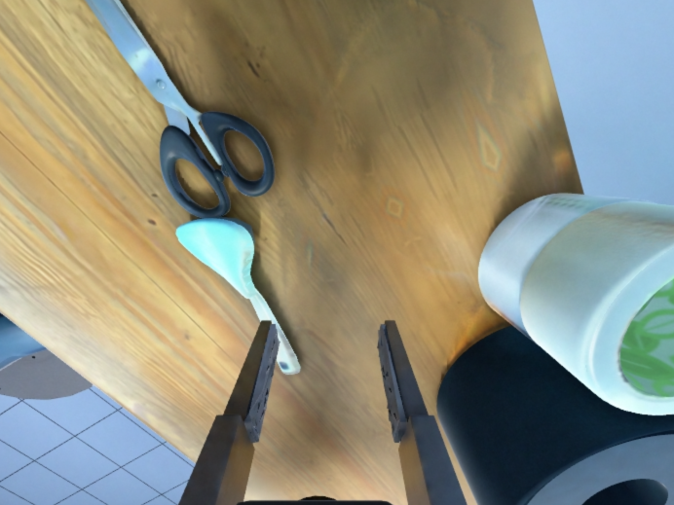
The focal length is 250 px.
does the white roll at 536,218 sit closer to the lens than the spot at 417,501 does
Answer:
No.
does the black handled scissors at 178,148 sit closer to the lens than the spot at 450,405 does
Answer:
Yes.
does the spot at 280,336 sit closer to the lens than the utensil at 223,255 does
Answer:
No.
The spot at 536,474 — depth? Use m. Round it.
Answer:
Close to 0.14 meters.
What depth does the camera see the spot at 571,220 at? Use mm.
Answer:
144 millimeters or so.
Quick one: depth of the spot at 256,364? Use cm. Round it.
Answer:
That's 9 centimeters.
